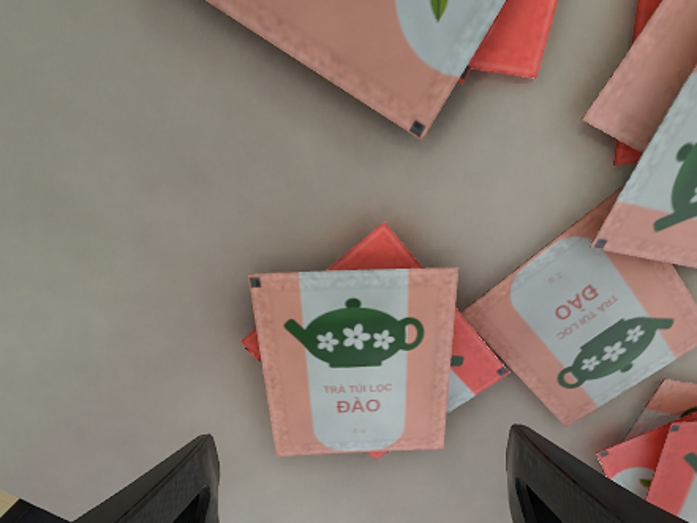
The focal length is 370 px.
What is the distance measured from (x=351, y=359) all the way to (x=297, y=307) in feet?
0.083

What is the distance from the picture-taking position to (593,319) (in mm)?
128

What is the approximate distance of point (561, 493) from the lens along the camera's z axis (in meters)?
0.064

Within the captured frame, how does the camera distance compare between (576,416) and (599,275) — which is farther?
(576,416)

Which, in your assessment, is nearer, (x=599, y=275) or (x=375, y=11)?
(x=375, y=11)

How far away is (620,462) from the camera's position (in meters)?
0.145

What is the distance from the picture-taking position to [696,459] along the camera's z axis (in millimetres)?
137

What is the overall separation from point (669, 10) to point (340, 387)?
13.8 centimetres

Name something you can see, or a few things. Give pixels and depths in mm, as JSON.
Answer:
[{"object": "pink tea packet", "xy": [367, 335], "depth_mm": 119}]

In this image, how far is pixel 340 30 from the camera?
0.095 metres

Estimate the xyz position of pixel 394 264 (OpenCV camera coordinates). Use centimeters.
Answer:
(1.5, 0.2, 11.9)

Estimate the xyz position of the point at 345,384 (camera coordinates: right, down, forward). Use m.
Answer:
(-0.001, 0.044, 0.125)

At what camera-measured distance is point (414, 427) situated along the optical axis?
0.133 metres

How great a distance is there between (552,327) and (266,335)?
10.2 centimetres

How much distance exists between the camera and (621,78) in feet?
0.335

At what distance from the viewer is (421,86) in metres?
0.099

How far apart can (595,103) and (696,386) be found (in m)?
0.123

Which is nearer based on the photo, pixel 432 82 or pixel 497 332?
pixel 432 82
